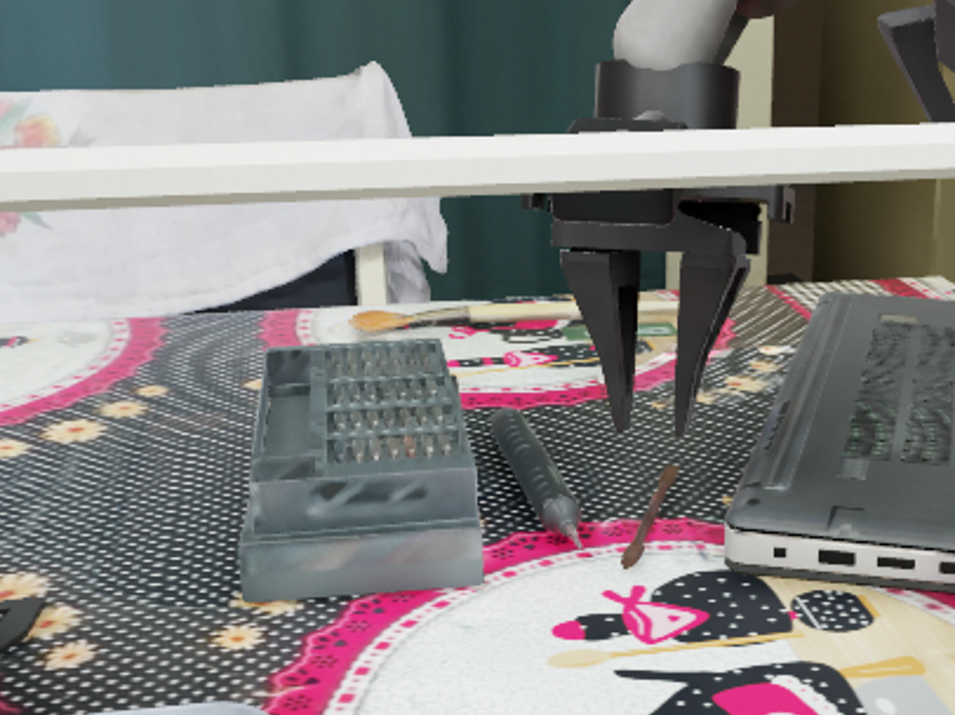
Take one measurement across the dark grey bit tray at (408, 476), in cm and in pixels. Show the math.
Physical span: about 9.0 cm
Edge pixels: (254, 441), (463, 425)
Span in pixels = sqrt((463 - 254)^2 + (441 - 425)^2) = 210 px
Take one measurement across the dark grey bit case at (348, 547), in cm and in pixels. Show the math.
Physical span: about 8.8 cm
Edge pixels: (237, 554), (481, 539)
Span in pixels = sqrt((481 - 237)^2 + (554 - 539)^2) = 244 px
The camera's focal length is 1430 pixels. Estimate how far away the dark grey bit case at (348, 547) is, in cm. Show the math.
Depth = focal length * physical span / span in pixels = 1430 * 8.8 / 244 = 51.6 cm
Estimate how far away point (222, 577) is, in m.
0.549
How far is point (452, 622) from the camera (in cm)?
51.6
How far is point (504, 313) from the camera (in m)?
0.892
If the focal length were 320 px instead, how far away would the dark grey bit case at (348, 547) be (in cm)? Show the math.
Depth = focal length * physical span / span in pixels = 320 * 8.8 / 244 = 11.5 cm
